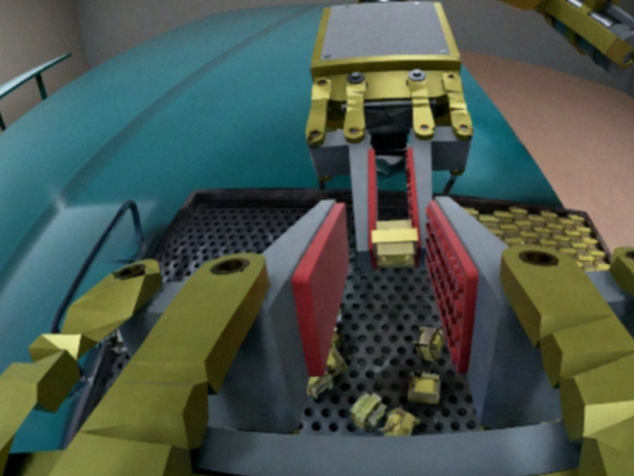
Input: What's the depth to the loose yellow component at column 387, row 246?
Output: Approximately 13.4 centimetres.
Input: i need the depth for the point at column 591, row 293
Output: Roughly 3.1 centimetres.
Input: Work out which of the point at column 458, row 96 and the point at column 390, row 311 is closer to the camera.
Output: The closer one is the point at column 458, row 96.
